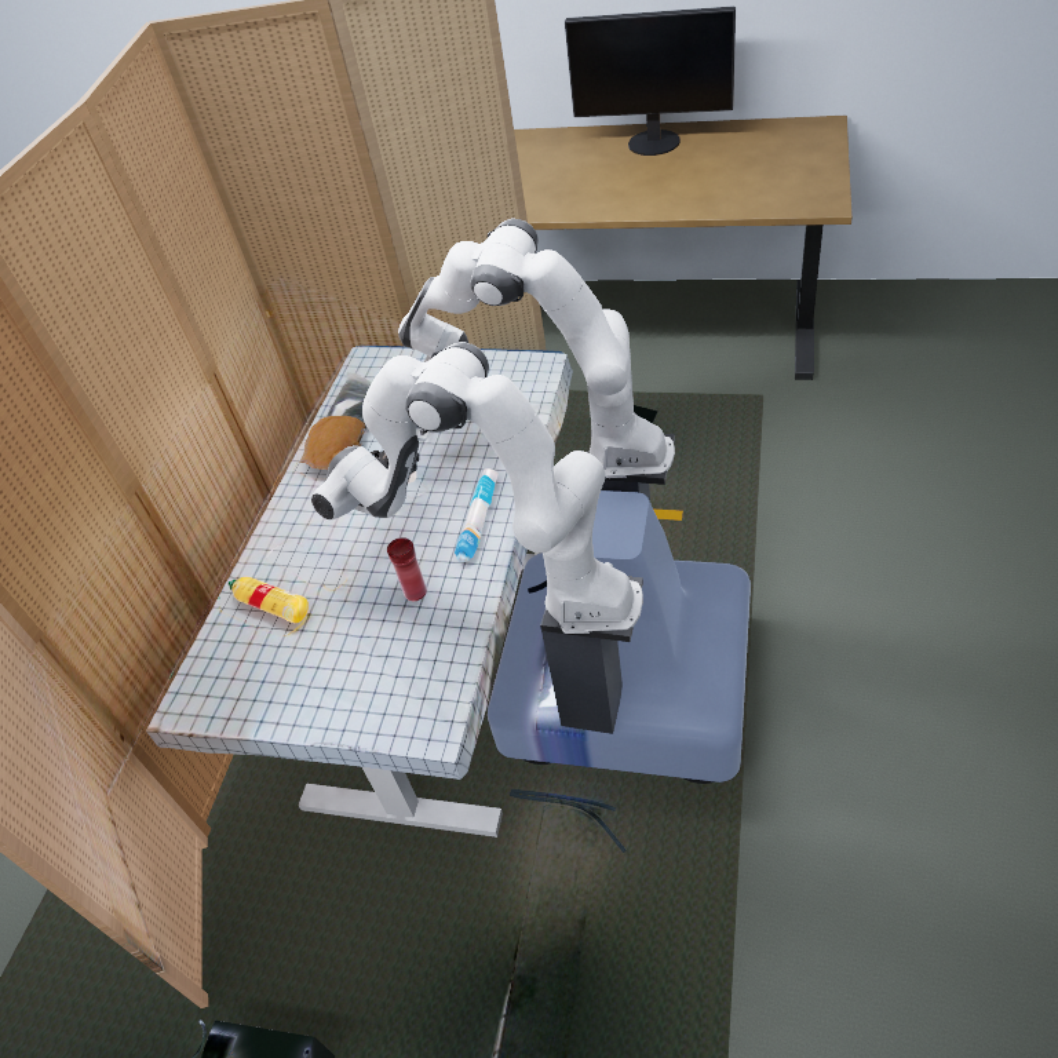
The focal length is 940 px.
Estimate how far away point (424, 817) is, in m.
2.627
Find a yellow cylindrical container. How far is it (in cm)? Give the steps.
Location: (278, 598)
Edges: (233, 585), (307, 612)
Apparent size = √((307 - 233)² + (612 - 585)²) = 79 px
Physical size ≈ 20.0 cm
Distance = focal length · physical size / apparent size = 940 · 20.0 / 79 = 238.0 cm
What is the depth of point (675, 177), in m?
3.458
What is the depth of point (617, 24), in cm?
332.4
